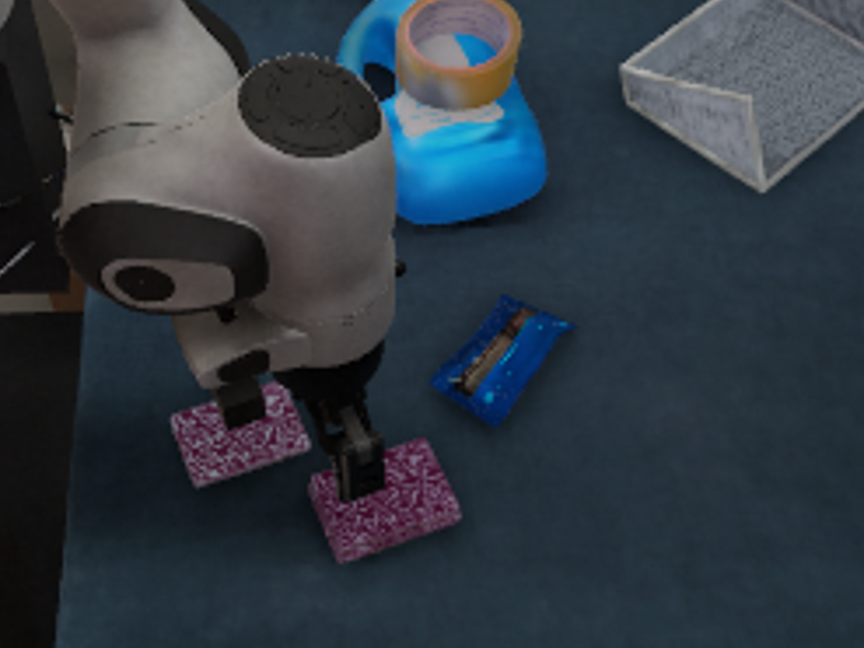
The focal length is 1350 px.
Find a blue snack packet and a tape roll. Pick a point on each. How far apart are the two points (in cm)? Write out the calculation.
Blue snack packet: pixel (470, 376), depth ≈ 100.2 cm
Tape roll: pixel (491, 12), depth ≈ 109.1 cm
Difference in the image plane ≈ 29.3 cm
Depth difference = 109.1 − 100.2 = 8.9 cm
Straight-line distance = √(difference in the image plane² + depth difference²) = √(29.3² + 8.9²) = 30.6 cm
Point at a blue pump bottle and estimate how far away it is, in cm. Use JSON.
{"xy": [449, 187], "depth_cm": 105.4}
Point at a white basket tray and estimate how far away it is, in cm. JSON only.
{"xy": [739, 64], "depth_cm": 119.2}
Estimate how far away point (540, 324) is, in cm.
102.7
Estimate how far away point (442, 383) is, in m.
1.01
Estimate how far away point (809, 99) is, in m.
1.17
